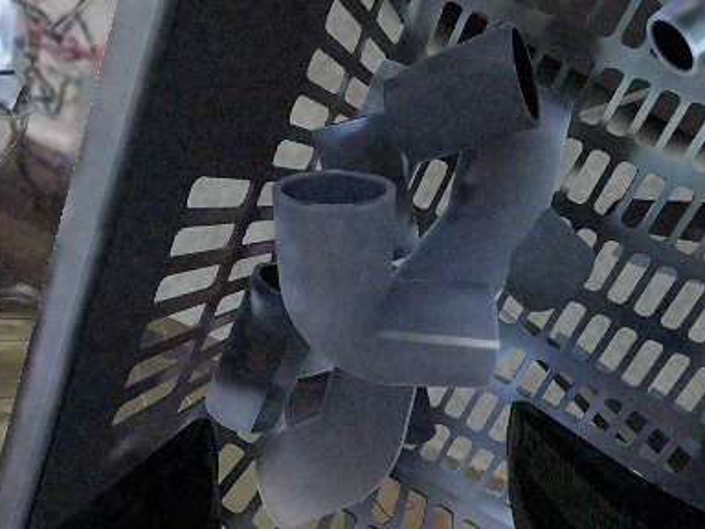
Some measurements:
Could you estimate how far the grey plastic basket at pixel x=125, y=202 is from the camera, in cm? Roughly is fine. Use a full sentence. From the lens, the grey plastic basket at pixel x=125, y=202 is about 13 cm away.
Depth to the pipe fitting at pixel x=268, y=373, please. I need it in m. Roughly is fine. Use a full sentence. The distance between the lens and the pipe fitting at pixel x=268, y=373 is 0.22 m.
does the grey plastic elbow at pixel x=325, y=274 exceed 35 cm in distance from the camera no
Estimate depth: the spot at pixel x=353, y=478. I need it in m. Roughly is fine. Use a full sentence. Along the camera's viewing axis, the spot at pixel x=353, y=478 is 0.21 m out.
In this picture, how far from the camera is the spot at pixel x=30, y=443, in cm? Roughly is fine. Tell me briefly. The spot at pixel x=30, y=443 sits 15 cm from the camera.
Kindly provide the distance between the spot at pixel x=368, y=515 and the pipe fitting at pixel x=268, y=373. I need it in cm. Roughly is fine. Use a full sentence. The vector from the spot at pixel x=368, y=515 to the pipe fitting at pixel x=268, y=373 has a length of 11 cm.
